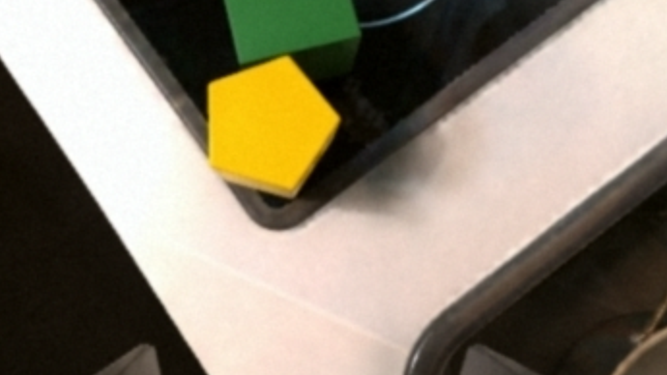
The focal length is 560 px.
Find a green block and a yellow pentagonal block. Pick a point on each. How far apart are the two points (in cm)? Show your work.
Green block: at (331, 31), depth ≈ 16.8 cm
Yellow pentagonal block: at (254, 149), depth ≈ 16.1 cm
Offset in the image plane ≈ 4.2 cm
Depth offset = 16.8 − 16.1 = 0.7 cm
Distance = √(offset in the image plane² + depth offset²) = √(4.2² + 0.7²) = 4.3 cm
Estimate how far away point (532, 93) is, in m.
0.208
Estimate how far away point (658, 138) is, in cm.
20.4
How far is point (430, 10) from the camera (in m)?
0.210
